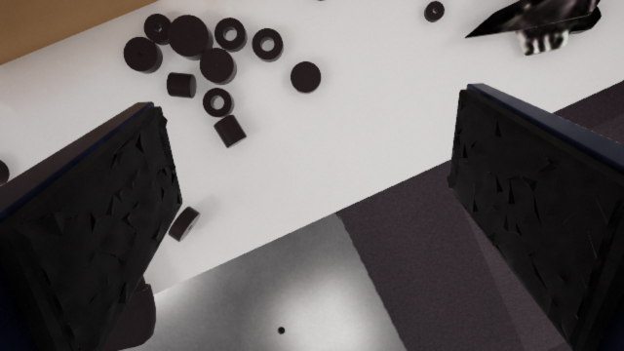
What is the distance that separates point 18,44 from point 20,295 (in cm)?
26.4

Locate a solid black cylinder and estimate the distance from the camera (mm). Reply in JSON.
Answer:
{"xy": [222, 63], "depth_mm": 242}

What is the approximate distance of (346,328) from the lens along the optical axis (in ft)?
2.073

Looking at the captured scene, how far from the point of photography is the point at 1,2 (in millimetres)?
196

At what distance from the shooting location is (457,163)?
90mm

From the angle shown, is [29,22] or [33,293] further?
[29,22]

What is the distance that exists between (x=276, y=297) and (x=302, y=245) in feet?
0.324

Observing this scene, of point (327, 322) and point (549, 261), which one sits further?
point (327, 322)

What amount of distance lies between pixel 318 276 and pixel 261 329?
0.427 feet

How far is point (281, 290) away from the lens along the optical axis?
62.7 centimetres

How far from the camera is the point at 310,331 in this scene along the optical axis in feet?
2.076

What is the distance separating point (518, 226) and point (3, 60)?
314 mm

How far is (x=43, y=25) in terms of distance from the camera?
22.9 centimetres

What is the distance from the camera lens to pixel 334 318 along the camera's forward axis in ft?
2.069

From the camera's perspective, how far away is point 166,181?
85 millimetres

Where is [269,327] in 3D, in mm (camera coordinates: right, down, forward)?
(-70, 252, 633)

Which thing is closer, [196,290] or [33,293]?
[33,293]

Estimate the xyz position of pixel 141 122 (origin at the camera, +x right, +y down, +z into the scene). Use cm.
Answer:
(-3.3, -1.0, 7.5)
